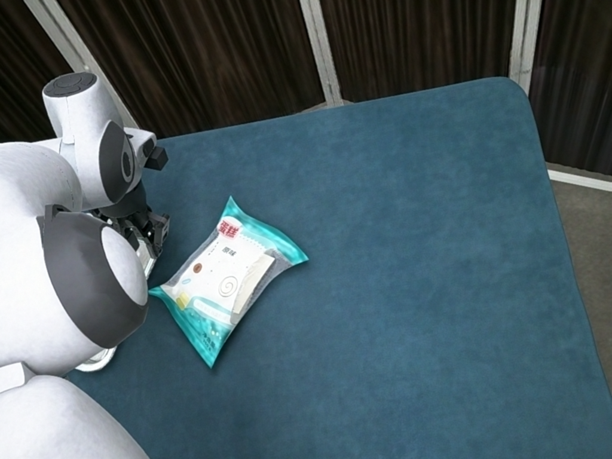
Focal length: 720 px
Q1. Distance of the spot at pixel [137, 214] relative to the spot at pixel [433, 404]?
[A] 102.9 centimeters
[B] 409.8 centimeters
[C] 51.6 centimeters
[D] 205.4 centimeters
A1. C

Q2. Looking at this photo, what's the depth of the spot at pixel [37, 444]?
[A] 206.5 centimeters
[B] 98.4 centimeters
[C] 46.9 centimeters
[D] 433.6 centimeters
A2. C

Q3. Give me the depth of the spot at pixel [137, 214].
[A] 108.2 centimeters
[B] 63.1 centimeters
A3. A

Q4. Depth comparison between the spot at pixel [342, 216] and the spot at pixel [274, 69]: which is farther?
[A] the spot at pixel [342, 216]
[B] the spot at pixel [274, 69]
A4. B

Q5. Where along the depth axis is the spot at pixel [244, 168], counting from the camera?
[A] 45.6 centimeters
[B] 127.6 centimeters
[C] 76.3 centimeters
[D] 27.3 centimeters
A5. B

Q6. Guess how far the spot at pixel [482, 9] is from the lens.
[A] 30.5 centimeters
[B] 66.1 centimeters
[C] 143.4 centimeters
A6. C

